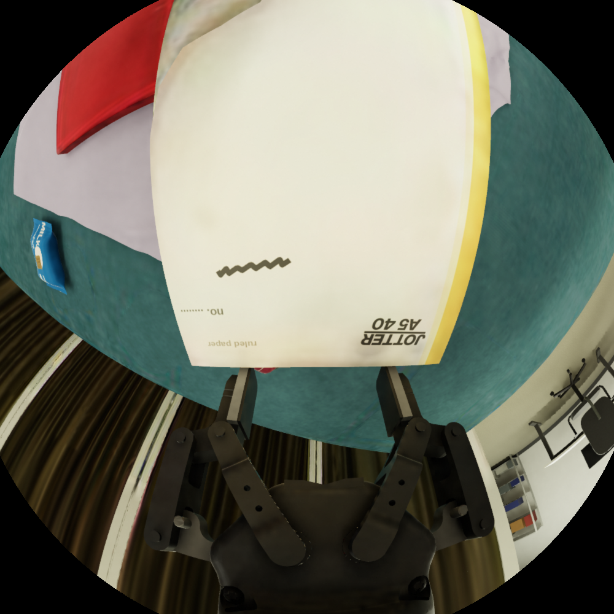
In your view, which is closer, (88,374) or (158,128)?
(158,128)

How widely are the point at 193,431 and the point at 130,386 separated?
81.5 cm

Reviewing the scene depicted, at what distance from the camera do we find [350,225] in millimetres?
86

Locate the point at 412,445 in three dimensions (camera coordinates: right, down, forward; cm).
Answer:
(4.6, 5.9, 8.1)

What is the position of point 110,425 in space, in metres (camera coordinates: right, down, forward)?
(-0.616, 0.373, 0.483)

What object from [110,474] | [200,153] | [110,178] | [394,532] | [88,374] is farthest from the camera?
[88,374]

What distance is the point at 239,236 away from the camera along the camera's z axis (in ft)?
0.288

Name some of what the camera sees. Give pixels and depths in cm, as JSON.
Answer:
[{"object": "blue snack packet", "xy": [48, 244], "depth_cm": 15.5}, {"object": "cream notepad", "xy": [285, 229], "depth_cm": 8.7}]

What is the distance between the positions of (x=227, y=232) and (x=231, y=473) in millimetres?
94

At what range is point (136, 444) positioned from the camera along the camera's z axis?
482mm

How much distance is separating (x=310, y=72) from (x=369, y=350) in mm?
127

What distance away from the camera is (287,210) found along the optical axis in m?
0.083

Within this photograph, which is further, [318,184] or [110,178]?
[110,178]

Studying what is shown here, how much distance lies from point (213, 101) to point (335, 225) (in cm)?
7.1

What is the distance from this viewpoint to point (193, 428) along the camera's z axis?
62.8 centimetres

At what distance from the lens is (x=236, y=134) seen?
0.223 ft

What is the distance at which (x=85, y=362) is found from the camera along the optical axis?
0.607m

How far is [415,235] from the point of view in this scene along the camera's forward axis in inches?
3.43
